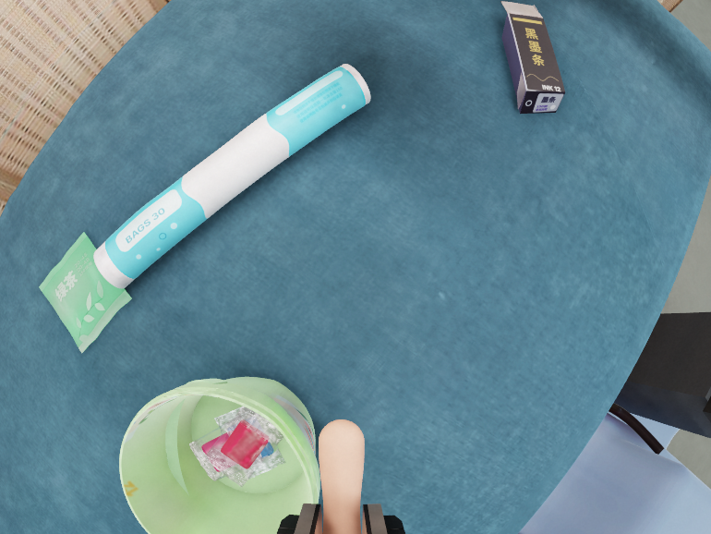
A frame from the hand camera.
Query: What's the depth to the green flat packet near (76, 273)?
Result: 35.1 cm
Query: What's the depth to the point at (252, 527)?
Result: 26.9 cm
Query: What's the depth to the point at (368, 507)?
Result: 12.9 cm
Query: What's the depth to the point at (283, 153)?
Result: 34.0 cm
